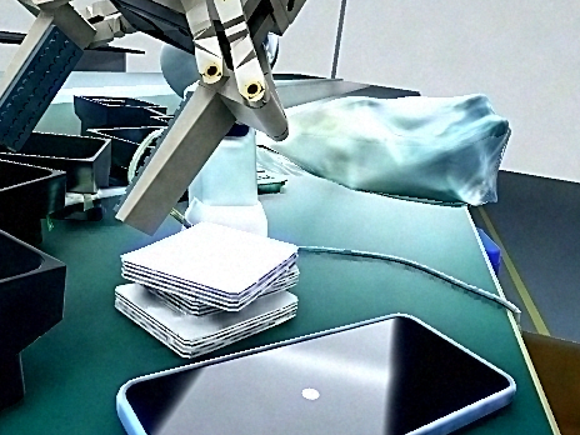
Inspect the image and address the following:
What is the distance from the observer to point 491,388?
0.731ft

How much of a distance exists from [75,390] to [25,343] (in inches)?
1.17

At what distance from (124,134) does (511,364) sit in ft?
1.332

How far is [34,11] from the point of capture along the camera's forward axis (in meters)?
0.238

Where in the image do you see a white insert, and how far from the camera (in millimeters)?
[228, 248], 285 millimeters

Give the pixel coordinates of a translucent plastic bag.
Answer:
[381,143]

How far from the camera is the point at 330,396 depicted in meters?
0.203

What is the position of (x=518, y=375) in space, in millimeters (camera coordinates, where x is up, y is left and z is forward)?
(-83, -119, 254)

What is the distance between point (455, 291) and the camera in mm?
351

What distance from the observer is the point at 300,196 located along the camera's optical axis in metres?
0.551

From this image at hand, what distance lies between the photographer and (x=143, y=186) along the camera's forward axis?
0.188 metres

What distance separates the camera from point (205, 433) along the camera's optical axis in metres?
0.175

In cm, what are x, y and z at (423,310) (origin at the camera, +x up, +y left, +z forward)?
(-6.1, -8.5, 31.6)

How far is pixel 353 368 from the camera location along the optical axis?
0.226 meters
